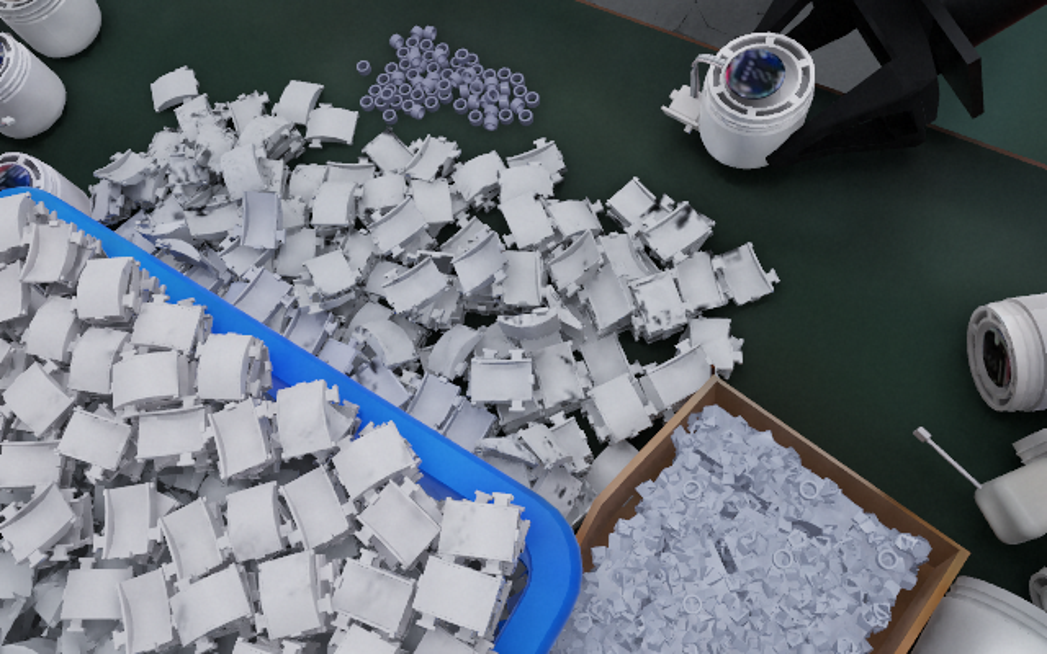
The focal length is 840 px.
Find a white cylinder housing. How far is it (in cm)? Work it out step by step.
Pixel: (769, 90)
Edge pixels: (703, 54), (793, 132)
Apparent size = √((793 − 703)² + (132 − 54)²) = 119 px
Actual size ≈ 6.1 cm
Depth = focal length × actual size / apparent size = 840 × 6.1 / 119 = 43.1 cm
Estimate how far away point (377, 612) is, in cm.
33.5
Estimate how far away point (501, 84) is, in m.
0.511
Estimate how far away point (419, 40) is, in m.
0.539
